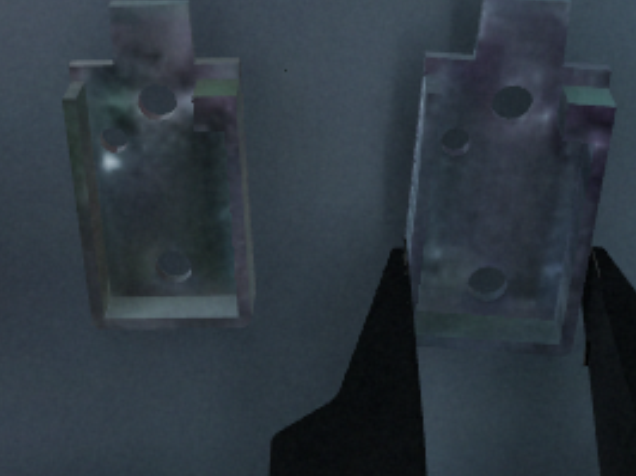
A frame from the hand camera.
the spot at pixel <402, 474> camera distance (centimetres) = 10.2
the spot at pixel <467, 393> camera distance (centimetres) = 16.2
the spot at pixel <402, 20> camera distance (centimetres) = 13.8
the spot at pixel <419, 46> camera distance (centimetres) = 14.0
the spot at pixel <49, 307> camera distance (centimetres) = 15.8
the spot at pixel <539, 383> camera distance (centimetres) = 16.1
